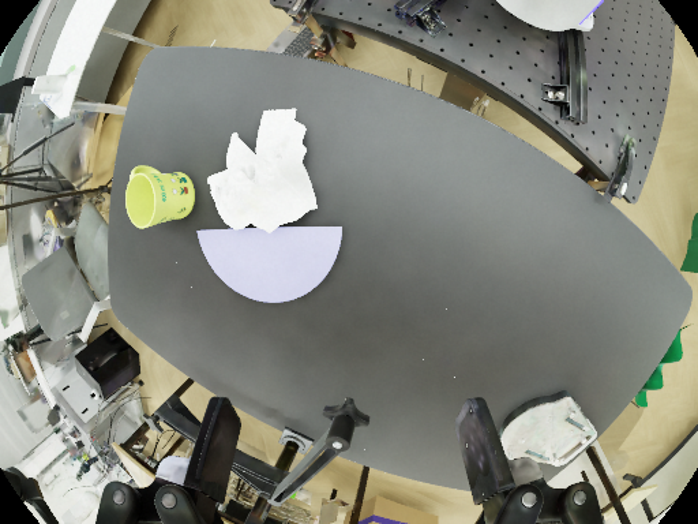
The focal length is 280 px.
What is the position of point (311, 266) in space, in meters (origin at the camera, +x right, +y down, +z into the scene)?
(-0.055, 0.007, 0.407)

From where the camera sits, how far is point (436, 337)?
0.401 meters

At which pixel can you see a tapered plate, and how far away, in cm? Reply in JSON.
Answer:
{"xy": [566, 431], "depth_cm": 37.7}

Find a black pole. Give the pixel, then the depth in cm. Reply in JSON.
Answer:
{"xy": [295, 438], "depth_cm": 51.5}

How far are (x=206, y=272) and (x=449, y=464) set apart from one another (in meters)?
0.644

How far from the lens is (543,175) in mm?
305

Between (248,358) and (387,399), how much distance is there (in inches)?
10.66

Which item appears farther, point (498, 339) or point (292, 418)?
point (292, 418)

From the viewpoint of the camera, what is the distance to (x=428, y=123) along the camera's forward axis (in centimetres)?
32.2

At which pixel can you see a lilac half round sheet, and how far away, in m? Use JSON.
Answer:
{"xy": [231, 257], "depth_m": 0.433}

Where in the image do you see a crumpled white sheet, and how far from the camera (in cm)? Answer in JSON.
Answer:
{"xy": [267, 175], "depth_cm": 33.3}

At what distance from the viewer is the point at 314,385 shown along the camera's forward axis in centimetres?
47.5

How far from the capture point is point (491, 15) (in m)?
0.240

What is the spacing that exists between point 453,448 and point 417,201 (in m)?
0.493

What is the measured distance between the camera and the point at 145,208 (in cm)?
38.4

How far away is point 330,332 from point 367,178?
0.242 metres

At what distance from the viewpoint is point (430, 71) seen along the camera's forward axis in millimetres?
890

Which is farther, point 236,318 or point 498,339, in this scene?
point 236,318

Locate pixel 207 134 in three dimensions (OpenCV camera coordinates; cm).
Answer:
(-23.3, -21.0, 38.7)

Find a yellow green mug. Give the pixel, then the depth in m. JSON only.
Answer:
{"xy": [157, 198], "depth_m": 0.334}

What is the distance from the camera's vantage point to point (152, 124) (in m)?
0.403
